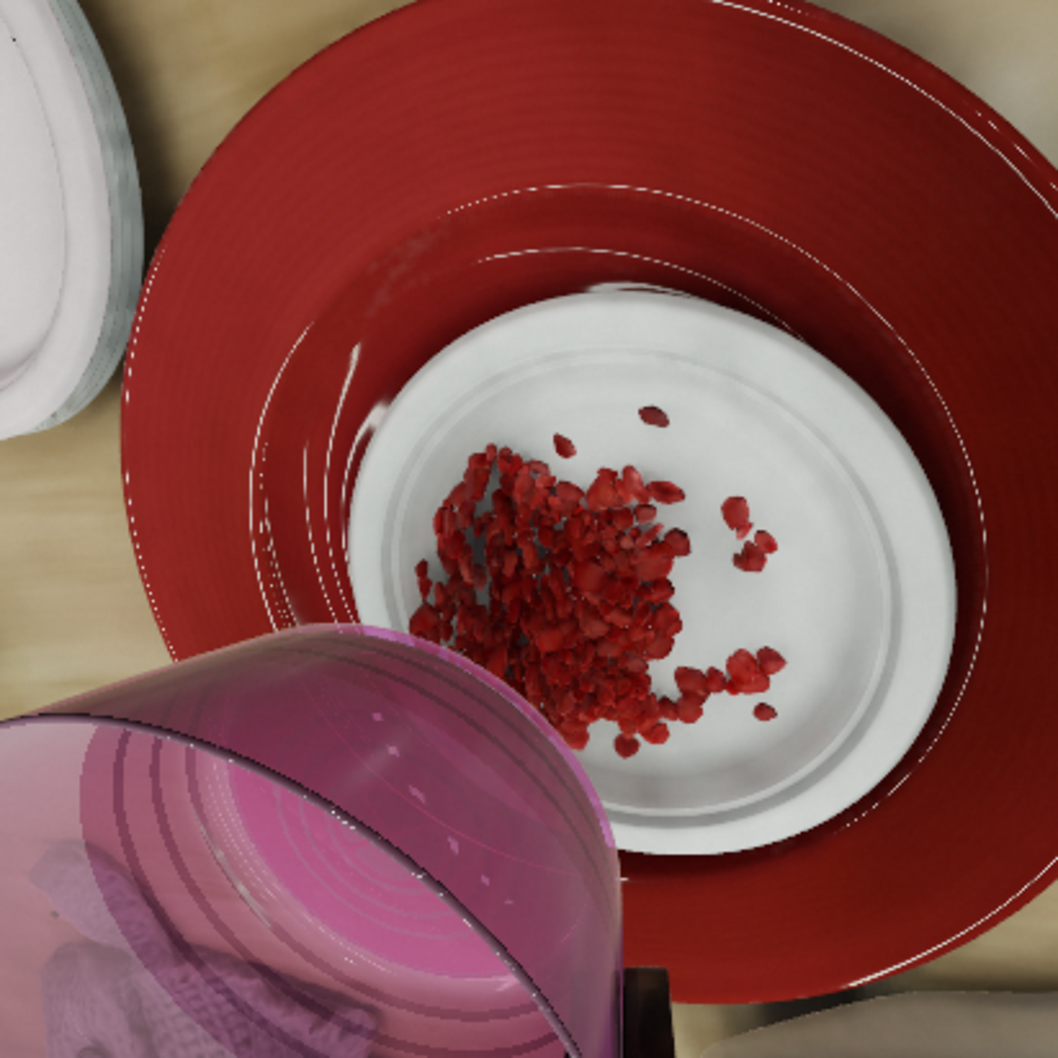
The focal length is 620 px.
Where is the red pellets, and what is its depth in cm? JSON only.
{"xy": [531, 621], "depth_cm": 16.2}
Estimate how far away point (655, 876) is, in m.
0.184
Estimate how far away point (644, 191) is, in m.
0.128
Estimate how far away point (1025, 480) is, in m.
0.125
